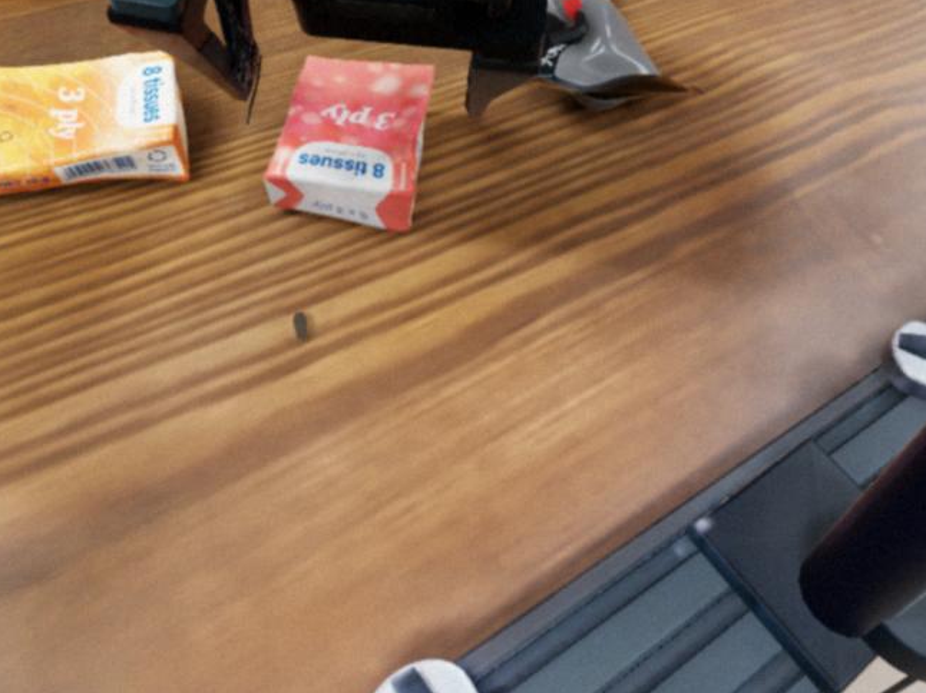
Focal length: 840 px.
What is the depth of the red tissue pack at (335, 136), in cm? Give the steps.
Physical size: about 5.4 cm
Opposite edges: (283, 128), (421, 150)
Apparent size = sqrt((421 - 283)^2 + (150 - 128)^2) = 140 px
Depth = focal length * physical size / apparent size = 840 * 5.4 / 140 = 32.4 cm
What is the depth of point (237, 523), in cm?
25.0
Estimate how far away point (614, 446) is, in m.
0.282
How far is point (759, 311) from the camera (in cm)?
32.9
